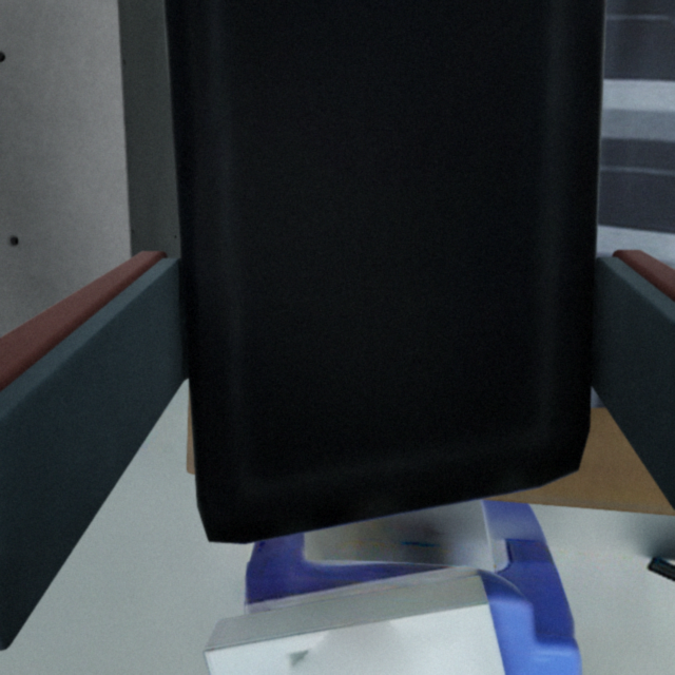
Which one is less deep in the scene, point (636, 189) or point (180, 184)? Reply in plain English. Between point (636, 189) and point (180, 184), the one more in the foreground is point (180, 184).
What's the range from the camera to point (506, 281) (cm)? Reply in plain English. The estimated depth of point (506, 281) from the camera is 9.2 cm.
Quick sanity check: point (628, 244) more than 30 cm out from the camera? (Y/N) N.
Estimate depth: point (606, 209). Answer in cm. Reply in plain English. In camera coordinates, point (606, 209) has a depth of 22.1 cm.
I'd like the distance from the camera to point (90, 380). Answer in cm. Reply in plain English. The depth of point (90, 380) is 6.9 cm.
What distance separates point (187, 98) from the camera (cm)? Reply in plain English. Point (187, 98) sits 9.3 cm from the camera.
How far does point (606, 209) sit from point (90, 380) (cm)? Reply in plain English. The vector from point (90, 380) to point (606, 209) has a length of 20.3 cm.
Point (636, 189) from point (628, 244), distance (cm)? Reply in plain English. Point (636, 189) and point (628, 244) sit about 1.9 cm from each other.
